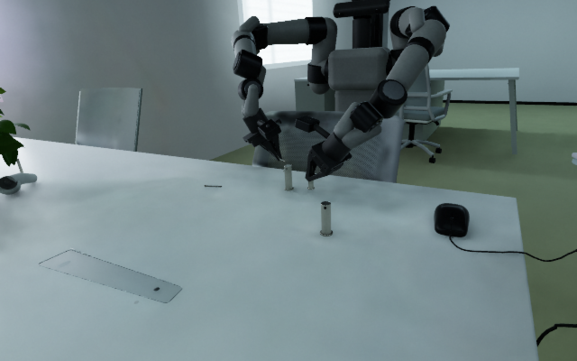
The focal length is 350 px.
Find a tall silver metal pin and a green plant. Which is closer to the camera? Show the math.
Tall silver metal pin: pixel (325, 223), depth ≈ 65.8 cm
Green plant: pixel (5, 129), depth ≈ 78.6 cm
Comparison: 65.8 < 78.6
Answer: tall silver metal pin
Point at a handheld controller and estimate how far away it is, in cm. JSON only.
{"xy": [13, 180], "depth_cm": 97.9}
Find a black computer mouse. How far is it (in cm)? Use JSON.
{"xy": [445, 220], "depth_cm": 64.7}
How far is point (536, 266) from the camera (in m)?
1.735
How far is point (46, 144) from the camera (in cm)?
157.2
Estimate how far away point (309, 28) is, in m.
1.156
